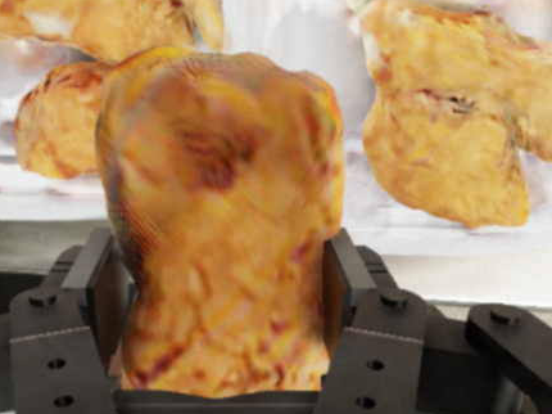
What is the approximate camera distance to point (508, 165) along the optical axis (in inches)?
11.41

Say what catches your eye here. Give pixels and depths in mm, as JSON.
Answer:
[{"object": "fried chicken", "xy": [456, 55], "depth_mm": 276}]

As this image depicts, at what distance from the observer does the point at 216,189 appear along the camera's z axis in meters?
0.131

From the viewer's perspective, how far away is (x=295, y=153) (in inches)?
5.21

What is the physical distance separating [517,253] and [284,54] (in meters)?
0.171

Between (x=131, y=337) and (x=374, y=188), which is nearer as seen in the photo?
(x=131, y=337)

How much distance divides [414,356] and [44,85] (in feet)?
0.704

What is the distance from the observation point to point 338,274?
0.128m

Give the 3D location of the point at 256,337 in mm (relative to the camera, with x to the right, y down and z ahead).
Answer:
(-4, 29, 133)

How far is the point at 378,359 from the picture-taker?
8.8 centimetres

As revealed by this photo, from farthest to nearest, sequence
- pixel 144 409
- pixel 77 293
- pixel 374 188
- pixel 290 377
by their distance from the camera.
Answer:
pixel 374 188 > pixel 290 377 > pixel 77 293 > pixel 144 409

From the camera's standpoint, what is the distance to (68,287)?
118mm

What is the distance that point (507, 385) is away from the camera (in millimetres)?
109

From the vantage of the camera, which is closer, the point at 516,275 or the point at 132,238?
the point at 132,238

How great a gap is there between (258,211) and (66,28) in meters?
0.150

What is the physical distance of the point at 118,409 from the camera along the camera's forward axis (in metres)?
0.084

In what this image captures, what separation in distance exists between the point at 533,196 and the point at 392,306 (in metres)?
0.236

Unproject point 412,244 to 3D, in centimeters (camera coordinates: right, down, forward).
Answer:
(6.6, 1.9, 30.4)
